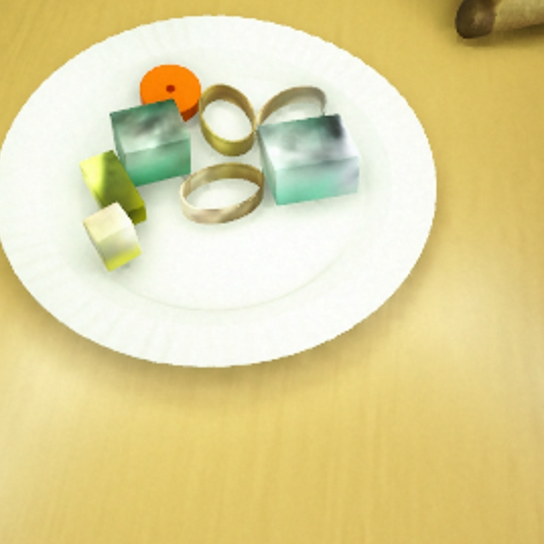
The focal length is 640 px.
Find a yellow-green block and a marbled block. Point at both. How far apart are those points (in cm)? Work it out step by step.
Yellow-green block: pixel (108, 167), depth ~ 33.1 cm
Marbled block: pixel (331, 153), depth ~ 32.1 cm
Offset across the image ~ 11.3 cm
Depth offset = 33.1 - 32.1 = 1.0 cm
Straight-line distance = sqrt(offset across the image**2 + depth offset**2) = sqrt(11.3**2 + 1.0**2) = 11.3 cm
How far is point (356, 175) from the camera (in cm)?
33.3
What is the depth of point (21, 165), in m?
0.331
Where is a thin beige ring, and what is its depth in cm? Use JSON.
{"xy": [199, 177], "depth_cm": 33.8}
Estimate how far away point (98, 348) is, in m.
0.303
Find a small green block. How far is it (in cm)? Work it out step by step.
Position in the image: (155, 134)
Opposite edges: (143, 105), (162, 180)
Span in the image = sqrt((162 - 143)**2 + (180 - 105)**2) = 77 px
Actual span ~ 3.8 cm
Depth = focal length * actual span / span in the image = 640 * 3.8 / 77 = 31.6 cm
